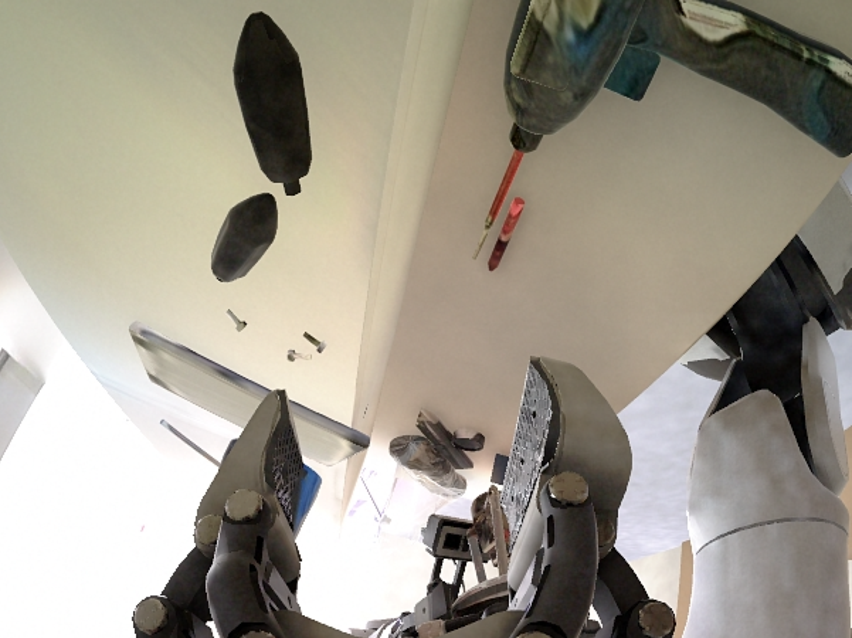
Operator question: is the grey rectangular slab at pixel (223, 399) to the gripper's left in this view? yes
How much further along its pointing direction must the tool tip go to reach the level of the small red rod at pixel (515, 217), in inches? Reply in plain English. The forward distance from the fingertips along the approach axis to the small red rod at pixel (515, 217) is 7.2 inches.
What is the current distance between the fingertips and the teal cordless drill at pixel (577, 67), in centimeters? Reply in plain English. The teal cordless drill at pixel (577, 67) lies roughly 15.8 centimeters from the fingertips.
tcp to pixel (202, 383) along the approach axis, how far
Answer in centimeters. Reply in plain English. Measured along the approach axis, the fingertips are short of pixel (202, 383) by 10.2 centimeters.
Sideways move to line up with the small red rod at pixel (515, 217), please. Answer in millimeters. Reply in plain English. The lateral move that lines the hand up with the small red rod at pixel (515, 217) is 75 millimeters right.
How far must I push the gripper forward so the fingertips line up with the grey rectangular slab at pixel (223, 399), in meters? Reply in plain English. The along-axis distance from the fingertips to the grey rectangular slab at pixel (223, 399) works out to 0.103 meters.
